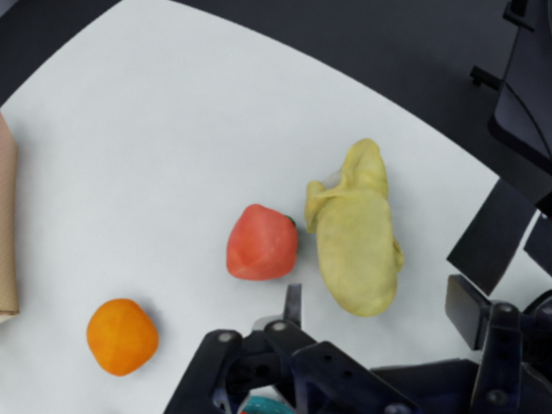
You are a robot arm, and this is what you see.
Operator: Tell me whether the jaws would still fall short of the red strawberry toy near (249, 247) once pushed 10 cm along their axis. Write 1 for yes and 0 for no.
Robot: 0
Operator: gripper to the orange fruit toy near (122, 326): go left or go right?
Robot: left
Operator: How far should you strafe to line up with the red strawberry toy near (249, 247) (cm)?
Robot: left by 7.1 cm
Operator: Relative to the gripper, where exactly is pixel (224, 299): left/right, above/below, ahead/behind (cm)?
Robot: left by 9.7 cm, down by 4.5 cm and forward by 7.9 cm
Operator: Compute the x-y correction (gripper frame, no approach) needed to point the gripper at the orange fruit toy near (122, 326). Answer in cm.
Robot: left by 16.2 cm and down by 4.6 cm
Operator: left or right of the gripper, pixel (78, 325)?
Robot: left
